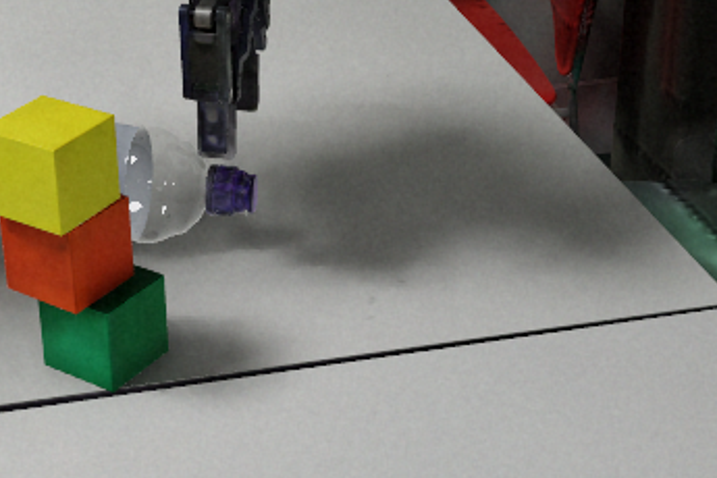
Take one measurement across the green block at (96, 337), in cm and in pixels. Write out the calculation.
Actual size ≈ 7.2 cm
Edges: (43, 357), (165, 312)
Apparent size = sqrt((165 - 43)^2 + (357 - 312)^2) = 130 px
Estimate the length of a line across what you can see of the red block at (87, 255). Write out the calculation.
Actual size ≈ 6.9 cm
Edges: (6, 271), (132, 247)
Apparent size = sqrt((132 - 6)^2 + (271 - 247)^2) = 128 px
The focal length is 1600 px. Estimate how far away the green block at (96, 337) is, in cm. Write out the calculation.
Distance = focal length * actual size / apparent size = 1600 * 7.2 / 130 = 88.6 cm
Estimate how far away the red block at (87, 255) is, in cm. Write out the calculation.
Distance = focal length * actual size / apparent size = 1600 * 6.9 / 128 = 86.2 cm
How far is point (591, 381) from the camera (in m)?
0.865
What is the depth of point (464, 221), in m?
1.029
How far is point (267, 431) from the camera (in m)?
0.831
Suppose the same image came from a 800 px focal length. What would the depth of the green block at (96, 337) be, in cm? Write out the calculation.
Distance = focal length * actual size / apparent size = 800 * 7.2 / 130 = 44.3 cm
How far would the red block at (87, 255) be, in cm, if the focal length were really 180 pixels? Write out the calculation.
Distance = focal length * actual size / apparent size = 180 * 6.9 / 128 = 9.7 cm
